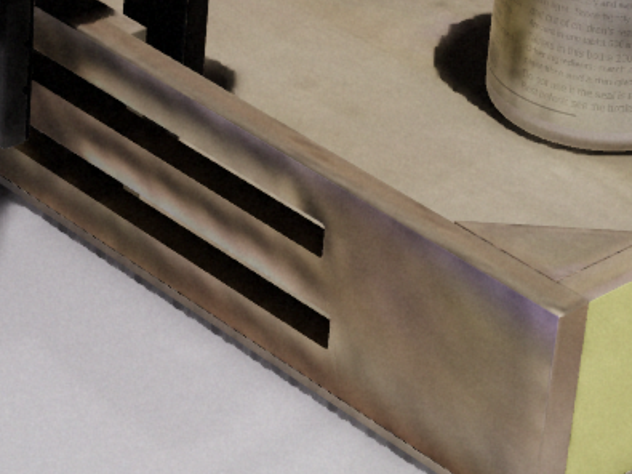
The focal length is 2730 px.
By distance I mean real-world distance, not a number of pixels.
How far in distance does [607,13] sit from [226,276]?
121mm

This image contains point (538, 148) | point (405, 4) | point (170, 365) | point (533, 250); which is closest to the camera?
point (533, 250)

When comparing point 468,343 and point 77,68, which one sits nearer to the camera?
point 468,343

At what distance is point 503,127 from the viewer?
2.200 ft

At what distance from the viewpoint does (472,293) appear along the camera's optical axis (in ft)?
1.715

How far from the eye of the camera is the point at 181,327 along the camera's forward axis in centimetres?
58.9

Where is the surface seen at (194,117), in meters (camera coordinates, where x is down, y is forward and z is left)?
(-0.025, 0.571, 0.025)

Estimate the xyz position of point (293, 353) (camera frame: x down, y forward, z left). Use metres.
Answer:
(0.024, 0.571, 0.005)

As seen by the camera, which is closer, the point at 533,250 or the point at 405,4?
the point at 533,250

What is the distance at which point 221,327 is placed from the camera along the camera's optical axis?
1.929ft

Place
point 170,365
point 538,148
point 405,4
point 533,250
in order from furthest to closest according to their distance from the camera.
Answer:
point 405,4
point 538,148
point 170,365
point 533,250

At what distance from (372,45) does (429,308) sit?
0.182 meters

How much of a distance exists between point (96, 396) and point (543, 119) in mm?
151

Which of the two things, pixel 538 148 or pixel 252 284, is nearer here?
pixel 252 284

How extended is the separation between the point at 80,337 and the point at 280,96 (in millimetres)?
116

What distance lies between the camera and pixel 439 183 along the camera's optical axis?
25.38 inches

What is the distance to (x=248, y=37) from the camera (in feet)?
2.307

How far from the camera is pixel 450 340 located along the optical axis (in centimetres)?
53.2

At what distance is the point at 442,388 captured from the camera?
1.766 feet

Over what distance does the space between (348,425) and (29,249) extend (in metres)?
0.094

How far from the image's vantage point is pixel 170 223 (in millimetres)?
602

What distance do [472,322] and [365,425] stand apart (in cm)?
4.7

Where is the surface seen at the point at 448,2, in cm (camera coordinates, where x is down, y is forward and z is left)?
(-6.3, 72.9, -3.6)
